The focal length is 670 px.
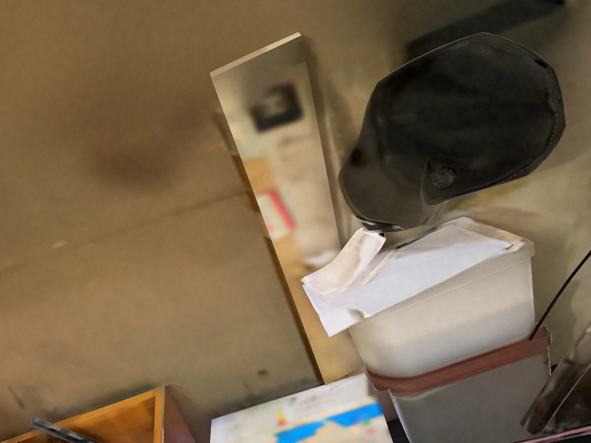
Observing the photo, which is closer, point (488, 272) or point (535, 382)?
point (488, 272)

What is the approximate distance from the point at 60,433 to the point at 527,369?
1.676ft

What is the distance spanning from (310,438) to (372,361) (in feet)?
0.507

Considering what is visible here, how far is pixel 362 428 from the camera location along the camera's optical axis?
773 millimetres

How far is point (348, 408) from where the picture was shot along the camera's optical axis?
2.486ft

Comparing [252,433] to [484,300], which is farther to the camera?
[252,433]

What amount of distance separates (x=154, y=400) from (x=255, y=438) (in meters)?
0.122

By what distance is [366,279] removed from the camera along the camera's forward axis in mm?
682

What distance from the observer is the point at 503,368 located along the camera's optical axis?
2.332ft

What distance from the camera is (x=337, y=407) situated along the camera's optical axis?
2.477 feet

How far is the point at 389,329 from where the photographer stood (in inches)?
26.22

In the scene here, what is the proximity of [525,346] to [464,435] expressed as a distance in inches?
5.12

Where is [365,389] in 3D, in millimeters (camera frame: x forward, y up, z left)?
(766, -191, -79)

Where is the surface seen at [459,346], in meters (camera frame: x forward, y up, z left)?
(0.696, -0.129, -0.169)

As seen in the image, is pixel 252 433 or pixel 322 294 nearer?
pixel 322 294

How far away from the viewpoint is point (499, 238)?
682 mm

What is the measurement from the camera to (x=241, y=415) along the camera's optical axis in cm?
79.6
